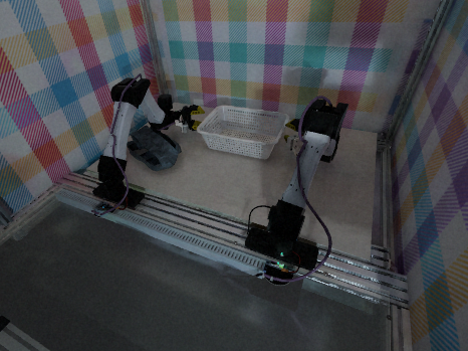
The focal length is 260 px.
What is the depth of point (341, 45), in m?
1.05
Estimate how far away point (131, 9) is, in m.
1.22
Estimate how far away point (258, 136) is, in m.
1.21
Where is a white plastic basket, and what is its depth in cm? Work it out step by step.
Position in the image: (281, 123)
Edge pixels: (199, 123), (281, 137)
Size in the image = √((281 − 199)² + (137 − 123)²) = 83 px
Actual size ≈ 35.6 cm
Distance from the camera = focal length × actual size / size in the image = 260 × 35.6 / 83 = 111.5 cm
